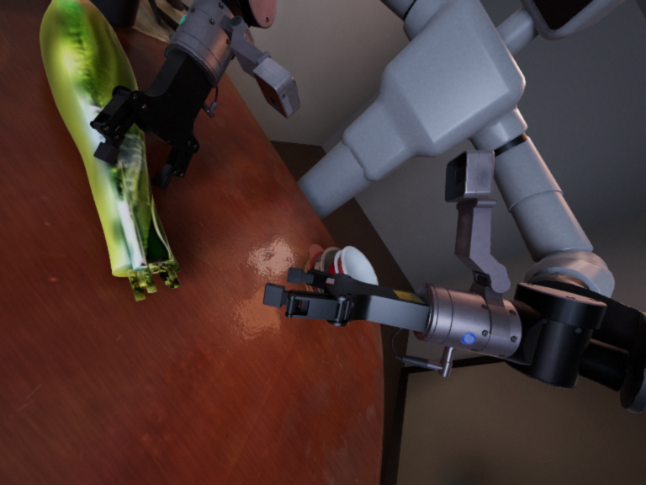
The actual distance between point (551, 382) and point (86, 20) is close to 0.628 m.
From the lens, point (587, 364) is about 0.179 m away.
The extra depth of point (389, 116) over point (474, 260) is 0.355 m.
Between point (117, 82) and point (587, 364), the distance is 0.556 m.
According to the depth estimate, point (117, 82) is 0.256 m from the camera.
